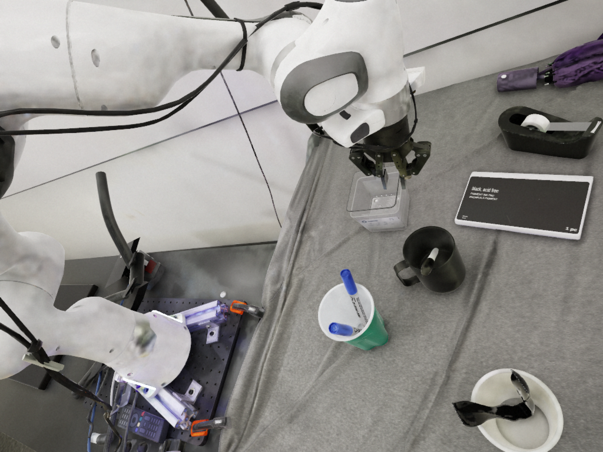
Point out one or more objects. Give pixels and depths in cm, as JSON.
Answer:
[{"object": "black mug", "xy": [449, 269], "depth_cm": 57.1}, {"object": "white tape roll", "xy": [530, 122], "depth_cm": 65.5}, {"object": "clear plastic box", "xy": [390, 219], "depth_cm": 71.3}, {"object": "black tape dispenser", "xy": [565, 144], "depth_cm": 62.7}, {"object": "purple umbrella", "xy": [590, 68], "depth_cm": 68.0}]

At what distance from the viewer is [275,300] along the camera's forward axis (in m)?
0.81

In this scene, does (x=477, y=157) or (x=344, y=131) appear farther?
(x=477, y=157)

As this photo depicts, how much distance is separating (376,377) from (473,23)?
0.73m

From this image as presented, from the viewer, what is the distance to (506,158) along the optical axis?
714 mm

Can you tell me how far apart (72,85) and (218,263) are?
27.51 inches

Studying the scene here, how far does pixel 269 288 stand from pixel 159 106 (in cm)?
52.2

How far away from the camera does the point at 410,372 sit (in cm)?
59.9

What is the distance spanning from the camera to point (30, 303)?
56.6 cm

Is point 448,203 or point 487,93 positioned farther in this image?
point 487,93

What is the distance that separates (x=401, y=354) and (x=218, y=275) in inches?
21.10

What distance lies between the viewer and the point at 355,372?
2.123ft

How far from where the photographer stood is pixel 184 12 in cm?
87.5

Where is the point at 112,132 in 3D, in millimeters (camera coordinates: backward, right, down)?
(-1354, -704, -349)

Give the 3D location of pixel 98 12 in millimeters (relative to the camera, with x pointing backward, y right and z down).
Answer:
(-348, -194, -204)

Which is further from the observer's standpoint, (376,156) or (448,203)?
(448,203)

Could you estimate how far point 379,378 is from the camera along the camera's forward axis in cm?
62.1

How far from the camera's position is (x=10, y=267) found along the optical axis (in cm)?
51.7
